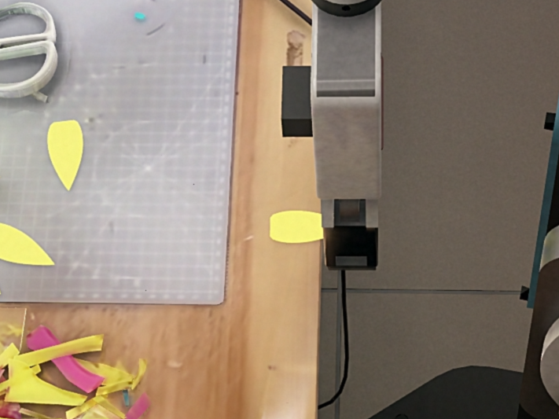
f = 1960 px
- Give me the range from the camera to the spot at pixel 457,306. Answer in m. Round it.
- 2.2 meters
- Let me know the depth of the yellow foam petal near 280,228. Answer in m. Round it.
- 1.4 meters
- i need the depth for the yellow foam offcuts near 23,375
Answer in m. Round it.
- 1.3 meters
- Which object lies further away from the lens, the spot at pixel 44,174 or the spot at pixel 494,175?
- the spot at pixel 494,175
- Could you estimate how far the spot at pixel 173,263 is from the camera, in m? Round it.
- 1.4 meters
